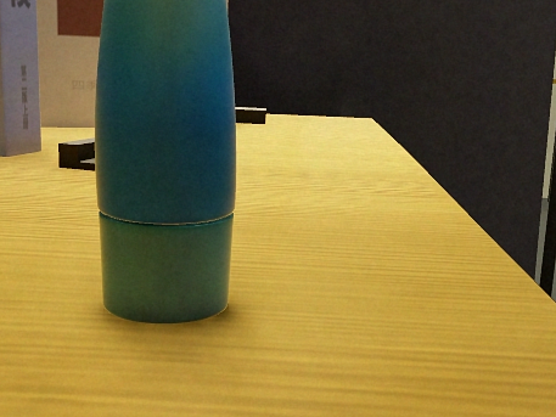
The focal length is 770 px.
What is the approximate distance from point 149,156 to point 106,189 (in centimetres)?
1.5

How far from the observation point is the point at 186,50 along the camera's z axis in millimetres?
163

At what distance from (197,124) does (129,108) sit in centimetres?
1.5

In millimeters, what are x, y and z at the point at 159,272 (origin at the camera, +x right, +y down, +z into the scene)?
(-27, 15, 176)

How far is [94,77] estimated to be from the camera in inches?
24.31

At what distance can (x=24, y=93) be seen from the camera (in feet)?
1.474

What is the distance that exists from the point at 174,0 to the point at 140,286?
64 millimetres

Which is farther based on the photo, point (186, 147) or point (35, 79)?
point (35, 79)

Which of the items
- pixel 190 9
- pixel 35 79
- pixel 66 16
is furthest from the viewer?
pixel 66 16

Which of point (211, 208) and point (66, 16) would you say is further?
point (66, 16)

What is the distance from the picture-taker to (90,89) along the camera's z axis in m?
0.618

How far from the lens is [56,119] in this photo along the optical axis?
61.4 cm

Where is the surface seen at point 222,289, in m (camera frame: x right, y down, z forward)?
(-0.014, 0.020, 0.186)

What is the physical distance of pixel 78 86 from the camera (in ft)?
2.017

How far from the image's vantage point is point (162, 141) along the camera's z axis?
0.167 meters

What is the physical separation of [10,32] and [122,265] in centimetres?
30.0

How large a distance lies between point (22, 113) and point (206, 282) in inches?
12.11

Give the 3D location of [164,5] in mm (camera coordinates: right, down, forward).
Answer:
(-24, -42, 160)

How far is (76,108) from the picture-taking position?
0.617m

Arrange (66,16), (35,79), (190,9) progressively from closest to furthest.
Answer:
(190,9) → (35,79) → (66,16)

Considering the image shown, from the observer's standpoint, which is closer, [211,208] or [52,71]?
[211,208]

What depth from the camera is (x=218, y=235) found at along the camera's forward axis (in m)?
0.181
